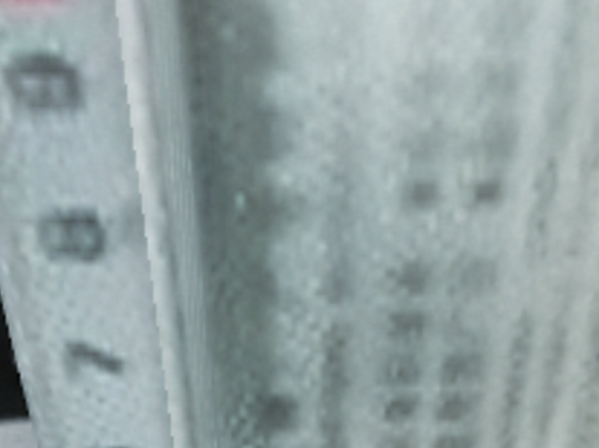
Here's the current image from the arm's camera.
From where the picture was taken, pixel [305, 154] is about 0.053 meters away.
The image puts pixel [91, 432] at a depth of 0.063 meters.
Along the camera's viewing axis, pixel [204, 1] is 0.049 meters out.
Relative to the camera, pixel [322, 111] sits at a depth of 0.051 meters.
